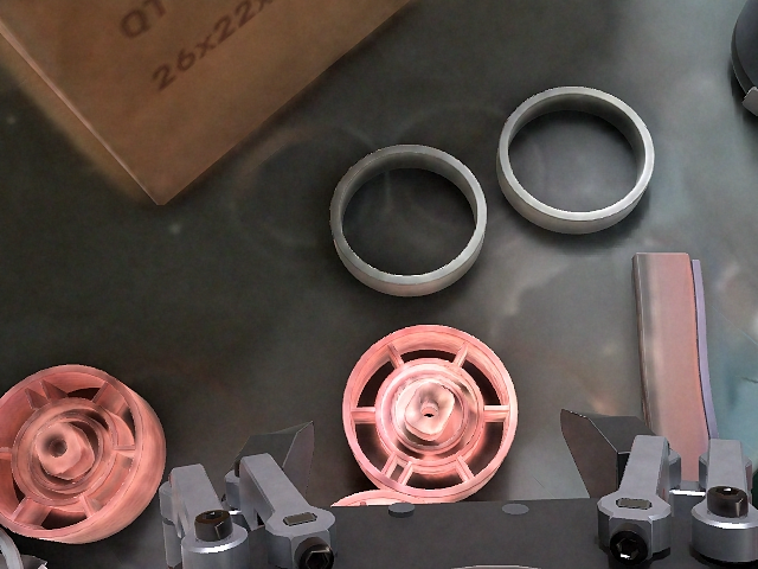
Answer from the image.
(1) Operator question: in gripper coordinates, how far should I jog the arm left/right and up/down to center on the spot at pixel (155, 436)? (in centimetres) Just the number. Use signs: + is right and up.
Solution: (-9.2, -1.2)
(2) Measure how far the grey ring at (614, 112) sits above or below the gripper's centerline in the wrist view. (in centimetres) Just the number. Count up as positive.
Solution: 9.9
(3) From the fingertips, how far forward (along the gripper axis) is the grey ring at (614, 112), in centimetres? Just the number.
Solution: 7.9
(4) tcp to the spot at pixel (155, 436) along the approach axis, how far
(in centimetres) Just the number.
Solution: 2.3
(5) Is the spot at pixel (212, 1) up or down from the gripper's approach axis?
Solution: up
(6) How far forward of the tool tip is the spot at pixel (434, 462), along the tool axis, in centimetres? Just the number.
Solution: 1.0
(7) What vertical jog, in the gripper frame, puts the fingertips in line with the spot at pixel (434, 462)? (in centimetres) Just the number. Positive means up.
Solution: -1.6
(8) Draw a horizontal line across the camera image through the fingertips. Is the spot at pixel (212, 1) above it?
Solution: yes
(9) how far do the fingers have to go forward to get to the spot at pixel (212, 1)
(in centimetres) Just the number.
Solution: 2.1
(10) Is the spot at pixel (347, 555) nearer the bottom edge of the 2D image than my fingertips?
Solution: yes
